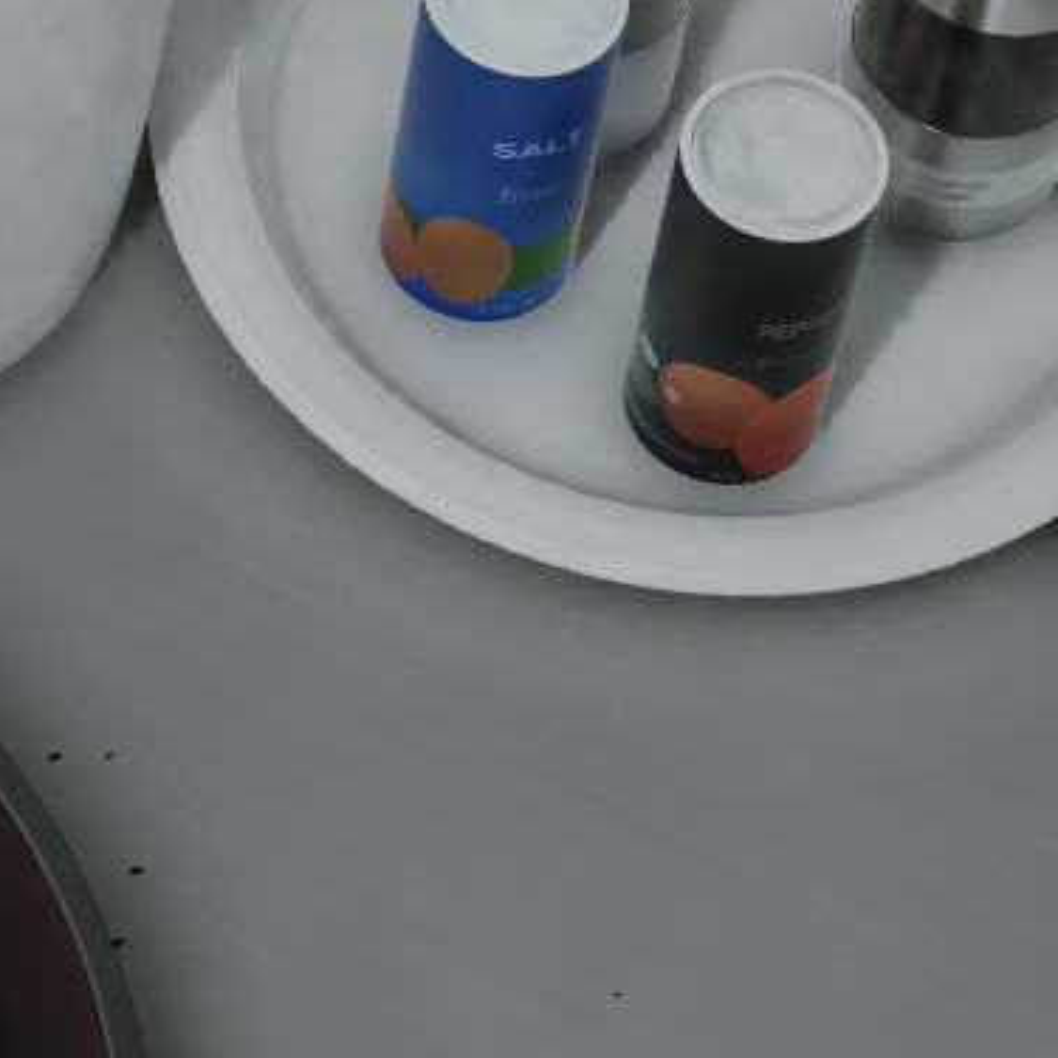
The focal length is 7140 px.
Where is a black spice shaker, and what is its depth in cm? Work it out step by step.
Position in the image: (754, 331)
Edge pixels: (654, 249), (851, 304)
Size in the image = √((851 − 654)² + (304 − 249)²) = 205 px
Actual size ≈ 4.0 cm
Distance = focal length × actual size ÷ size in the image = 7140 × 4.0 ÷ 205 = 139.3 cm
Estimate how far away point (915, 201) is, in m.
1.48
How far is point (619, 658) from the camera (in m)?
1.43
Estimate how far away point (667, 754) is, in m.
1.42
